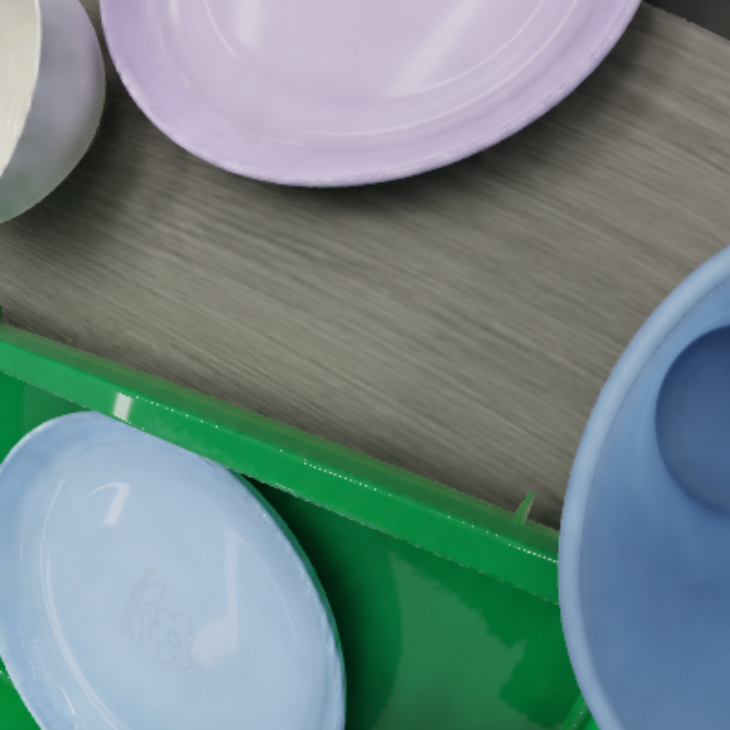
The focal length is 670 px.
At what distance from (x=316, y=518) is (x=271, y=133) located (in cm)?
13.8

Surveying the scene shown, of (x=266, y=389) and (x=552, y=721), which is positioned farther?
(x=266, y=389)

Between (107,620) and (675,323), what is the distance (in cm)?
28.4

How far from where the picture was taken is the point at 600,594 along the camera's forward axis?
3.55 inches

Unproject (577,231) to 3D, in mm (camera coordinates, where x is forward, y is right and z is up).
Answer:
(199, 66, 42)

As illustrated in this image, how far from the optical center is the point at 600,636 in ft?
0.281

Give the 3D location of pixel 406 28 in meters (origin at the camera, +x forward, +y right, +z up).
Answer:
(0.207, 0.018, 0.113)

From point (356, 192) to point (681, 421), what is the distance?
0.127 metres

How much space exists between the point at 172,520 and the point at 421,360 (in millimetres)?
120

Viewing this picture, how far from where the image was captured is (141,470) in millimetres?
259

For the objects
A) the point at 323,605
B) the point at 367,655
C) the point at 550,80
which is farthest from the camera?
the point at 367,655

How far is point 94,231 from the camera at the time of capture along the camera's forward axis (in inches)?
10.68

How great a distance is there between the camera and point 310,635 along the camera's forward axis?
0.232 meters

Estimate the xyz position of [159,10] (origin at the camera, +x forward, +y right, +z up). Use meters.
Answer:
(0.235, -0.074, 0.145)

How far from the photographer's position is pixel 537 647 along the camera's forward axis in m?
0.207

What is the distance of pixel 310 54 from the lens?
0.221m

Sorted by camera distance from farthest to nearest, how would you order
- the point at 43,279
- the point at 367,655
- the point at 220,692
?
the point at 43,279, the point at 220,692, the point at 367,655

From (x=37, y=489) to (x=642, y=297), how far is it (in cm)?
26.0

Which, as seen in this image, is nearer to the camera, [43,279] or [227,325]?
[227,325]

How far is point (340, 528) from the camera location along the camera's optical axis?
0.232 m

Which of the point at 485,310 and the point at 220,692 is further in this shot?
the point at 220,692

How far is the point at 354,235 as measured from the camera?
22.7cm

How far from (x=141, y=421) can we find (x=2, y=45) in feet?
0.682
